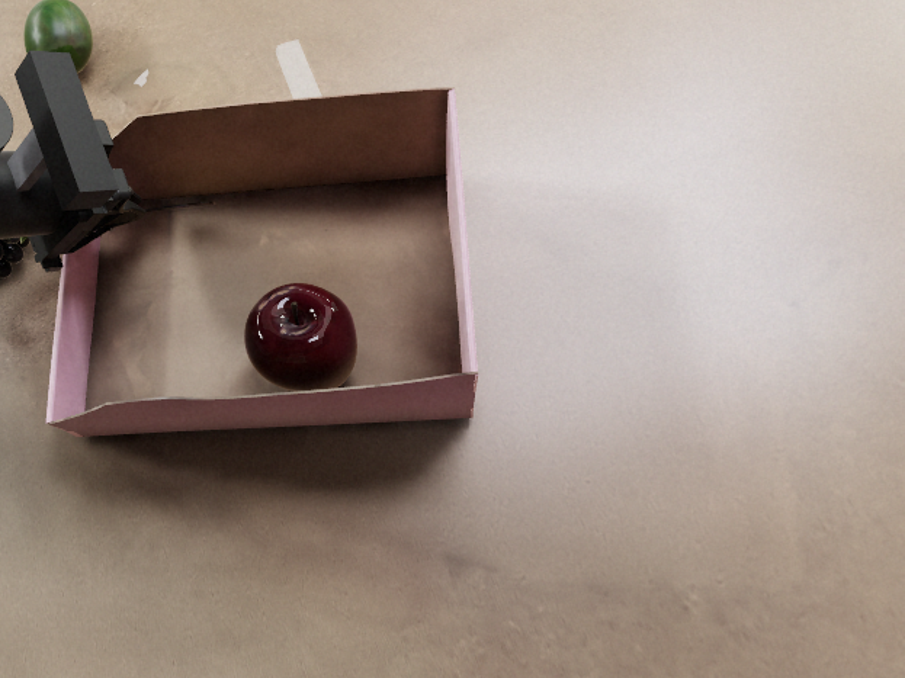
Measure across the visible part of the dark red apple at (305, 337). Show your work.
Real size ≈ 7.9 cm
Edges: (244, 337), (357, 337)
Size in the image = 357 - 244 = 113 px
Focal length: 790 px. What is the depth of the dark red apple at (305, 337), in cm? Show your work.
Depth = focal length × real size / size in the image = 790 × 7.9 / 113 = 55.2 cm
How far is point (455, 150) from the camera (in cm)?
52.9
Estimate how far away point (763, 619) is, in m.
0.516
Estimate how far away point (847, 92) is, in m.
0.637
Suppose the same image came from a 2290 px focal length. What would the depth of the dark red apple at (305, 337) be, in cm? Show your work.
Depth = focal length × real size / size in the image = 2290 × 7.9 / 113 = 160.1 cm
